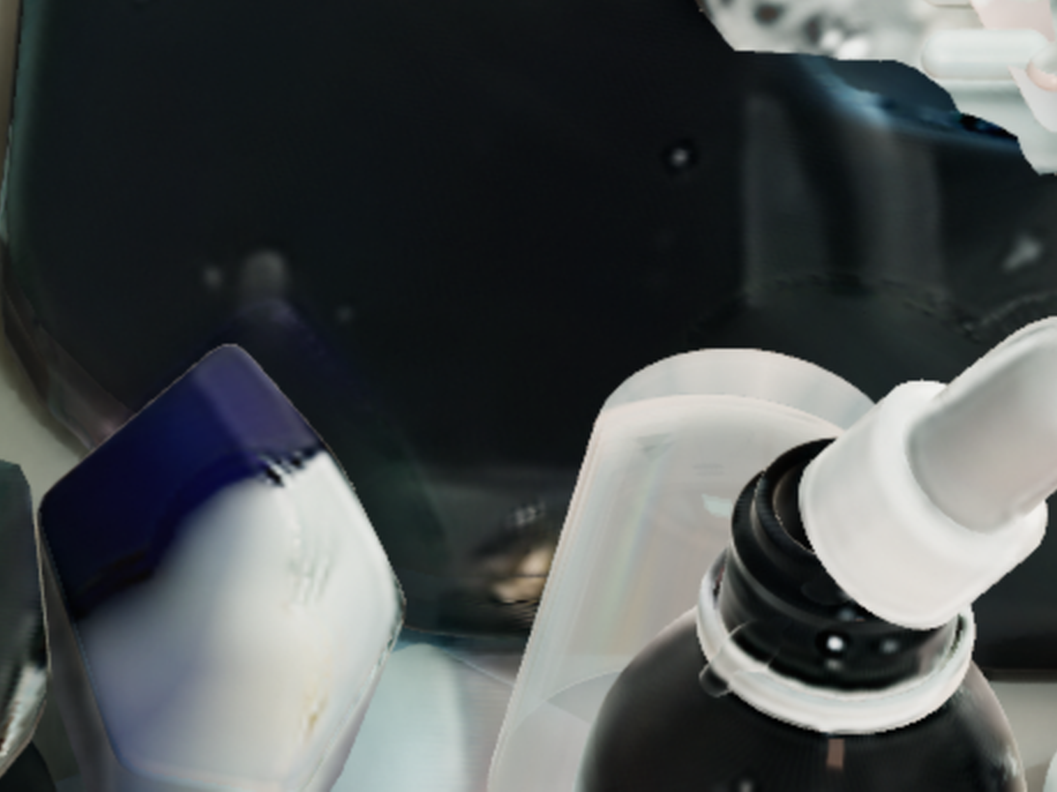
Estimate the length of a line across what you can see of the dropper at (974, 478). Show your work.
True size ≈ 2.2 cm
Edges: (897, 388), (1035, 549)
Apparent size = √((1035 − 897)² + (549 − 388)²) = 212 px
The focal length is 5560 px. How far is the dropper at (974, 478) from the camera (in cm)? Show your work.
Depth = focal length × true size / apparent size = 5560 × 2.2 / 212 = 57.7 cm
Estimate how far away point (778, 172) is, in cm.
75.2
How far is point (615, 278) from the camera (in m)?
0.73
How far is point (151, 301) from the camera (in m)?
0.73
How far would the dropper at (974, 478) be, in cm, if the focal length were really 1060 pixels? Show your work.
Depth = focal length × true size / apparent size = 1060 × 2.2 / 212 = 11.0 cm
